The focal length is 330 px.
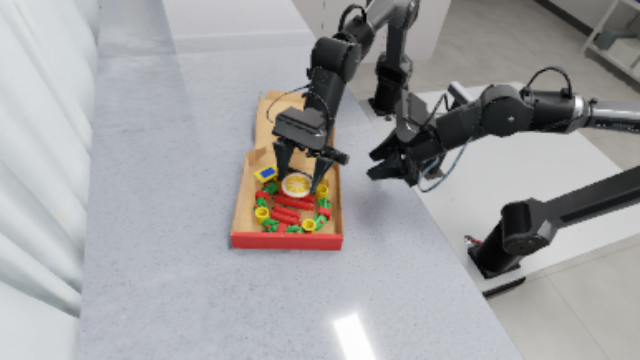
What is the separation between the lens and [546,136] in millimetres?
1043

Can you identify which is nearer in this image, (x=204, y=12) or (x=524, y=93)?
(x=524, y=93)

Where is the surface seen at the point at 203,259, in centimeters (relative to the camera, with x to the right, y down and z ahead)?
(-19.1, 13.7, 57.1)

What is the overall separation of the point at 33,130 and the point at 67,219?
151mm

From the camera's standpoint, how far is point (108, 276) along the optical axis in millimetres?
543

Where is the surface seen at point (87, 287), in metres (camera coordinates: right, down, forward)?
(-0.349, 0.167, 0.529)

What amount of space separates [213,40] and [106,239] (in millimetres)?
695

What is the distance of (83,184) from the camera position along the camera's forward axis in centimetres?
69.8

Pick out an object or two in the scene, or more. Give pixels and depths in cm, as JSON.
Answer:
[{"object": "wreath", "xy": [271, 224], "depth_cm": 59.7}]

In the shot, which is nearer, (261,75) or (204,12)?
(261,75)

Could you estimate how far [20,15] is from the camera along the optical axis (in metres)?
0.610

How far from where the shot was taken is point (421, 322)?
516 millimetres

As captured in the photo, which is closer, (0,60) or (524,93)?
(524,93)

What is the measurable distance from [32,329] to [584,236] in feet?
3.533

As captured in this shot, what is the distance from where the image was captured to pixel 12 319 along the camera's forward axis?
387 mm

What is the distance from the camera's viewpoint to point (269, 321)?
0.507 metres

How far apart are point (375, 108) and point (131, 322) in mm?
828

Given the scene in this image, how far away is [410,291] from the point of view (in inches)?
21.71
